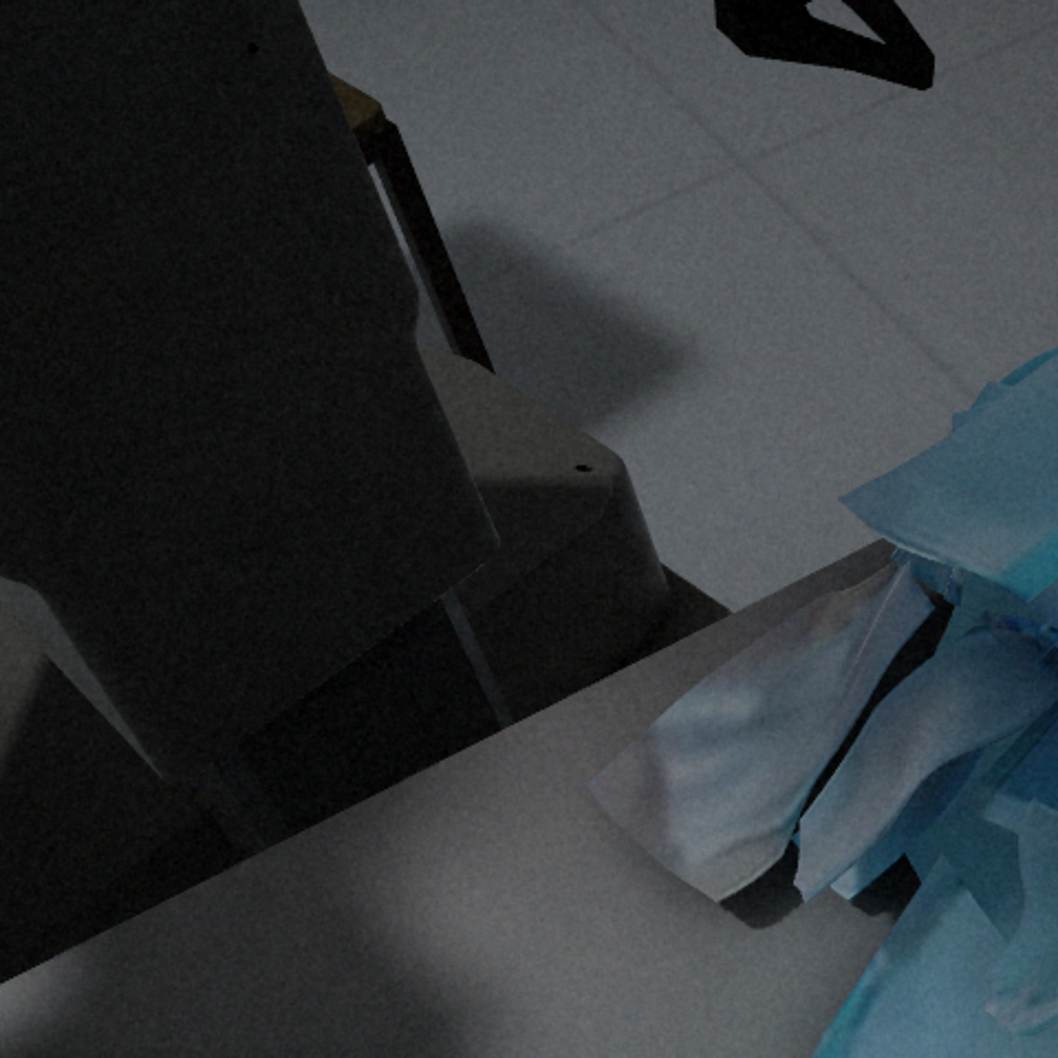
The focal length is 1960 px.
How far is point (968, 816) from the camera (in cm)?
41.7
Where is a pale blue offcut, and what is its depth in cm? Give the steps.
Location: (741, 803)
Edge pixels: (649, 852), (927, 595)
Size in the image = √((927 - 649)² + (852 - 595)²) = 379 px
Actual size ≈ 8.3 cm
Depth = focal length × actual size / size in the image = 1960 × 8.3 / 379 = 42.9 cm
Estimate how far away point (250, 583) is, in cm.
73.8
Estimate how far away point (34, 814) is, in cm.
94.1
